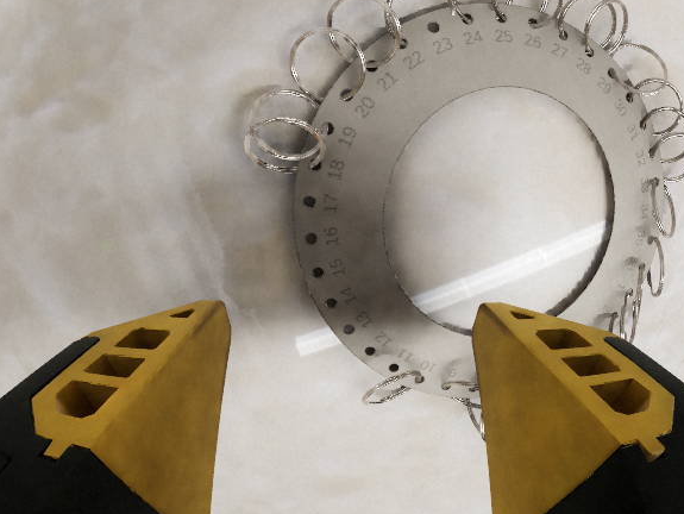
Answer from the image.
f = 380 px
(1) Distance of the grey ring at pixel <592, 93> from the lens? Round it. Don't use digits.
Solution: ten centimetres
(2) How far into the scene is pixel <22, 239>, counting from the camera? Round it. Don't use digits.
Solution: twelve centimetres
(3) distance from camera to pixel <464, 491>? Round it. Don't use digits.
Solution: sixteen centimetres
(4) What's the difference between how far pixel <257, 149> is and how far pixel <512, 389> is from the camera? Round it. Don't use digits.
Solution: four centimetres
